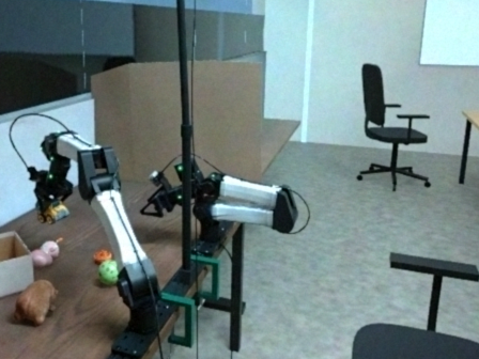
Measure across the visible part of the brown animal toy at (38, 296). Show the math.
True size ≈ 9.8 cm
Edge pixels: (31, 320), (43, 280)
Apparent size = √((43 - 31)² + (320 - 280)²) = 42 px
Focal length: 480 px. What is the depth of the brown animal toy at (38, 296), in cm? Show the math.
Distance = focal length · true size / apparent size = 480 · 9.8 / 42 = 112.0 cm
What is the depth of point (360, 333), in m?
1.563
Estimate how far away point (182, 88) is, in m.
1.226
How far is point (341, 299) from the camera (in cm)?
261.8
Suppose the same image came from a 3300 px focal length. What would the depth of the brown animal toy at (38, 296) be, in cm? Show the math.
Distance = focal length · true size / apparent size = 3300 · 9.8 / 42 = 770.0 cm
